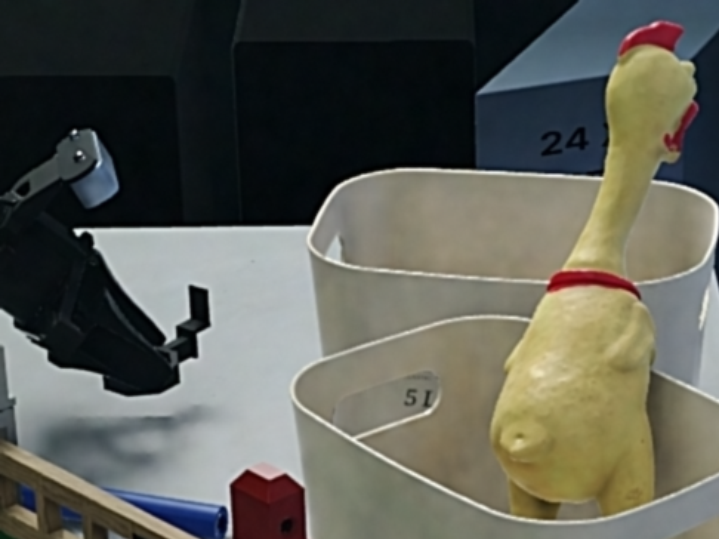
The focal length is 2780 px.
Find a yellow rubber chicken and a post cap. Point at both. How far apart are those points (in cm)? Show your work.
Yellow rubber chicken: pixel (580, 344), depth ≈ 149.9 cm
Post cap: pixel (271, 526), depth ≈ 126.4 cm
Difference across the image ≈ 17.5 cm
Depth difference = 149.9 - 126.4 = 23.5 cm
Straight-line distance = √(difference across the image² + depth difference²) = √(17.5² + 23.5²) = 29.3 cm
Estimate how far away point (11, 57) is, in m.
2.850
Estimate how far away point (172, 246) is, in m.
2.085
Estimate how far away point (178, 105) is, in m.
2.821
